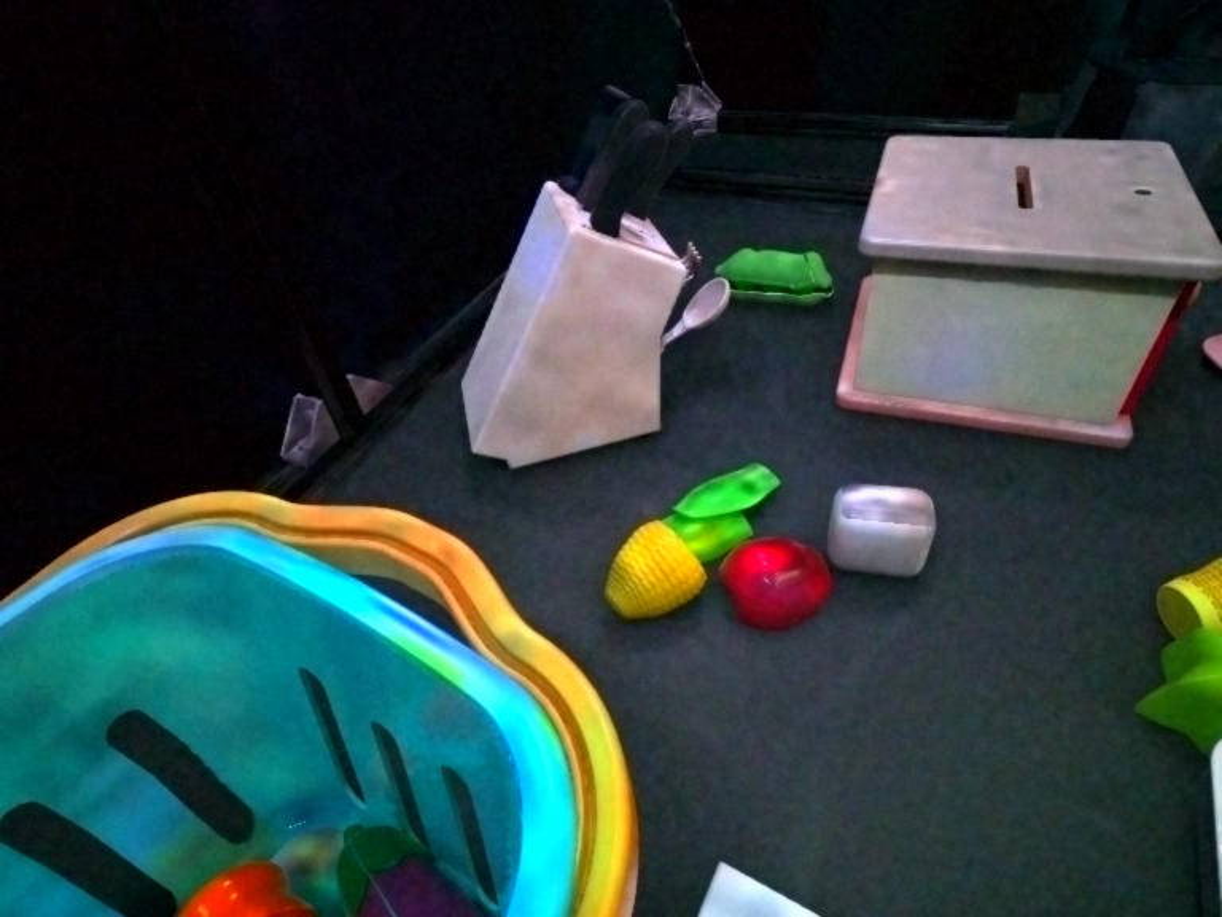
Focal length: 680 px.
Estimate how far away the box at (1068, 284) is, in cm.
31.0
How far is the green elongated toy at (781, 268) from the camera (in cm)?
48.2
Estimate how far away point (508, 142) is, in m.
0.517
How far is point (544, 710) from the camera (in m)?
0.153
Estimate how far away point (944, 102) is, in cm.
73.6
